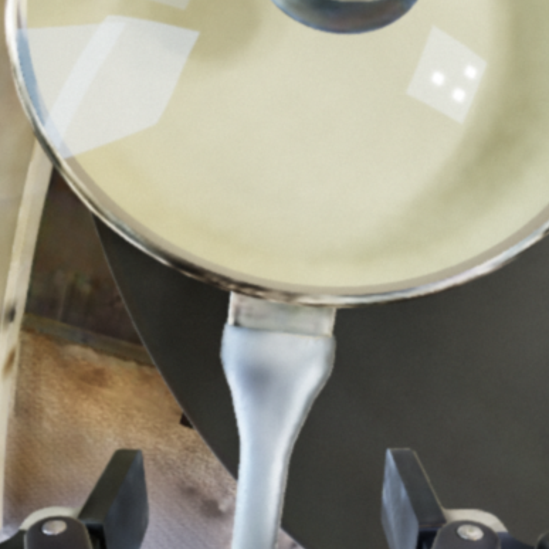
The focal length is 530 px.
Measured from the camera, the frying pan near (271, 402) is 22.1 centimeters away.
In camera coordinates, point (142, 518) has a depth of 11.9 centimeters.
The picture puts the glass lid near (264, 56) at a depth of 17.5 centimeters.
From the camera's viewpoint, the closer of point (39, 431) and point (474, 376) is point (474, 376).
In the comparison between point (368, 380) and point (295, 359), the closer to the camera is point (295, 359).
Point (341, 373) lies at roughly 29.4 centimeters from the camera.
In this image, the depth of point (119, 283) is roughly 28.7 centimeters.
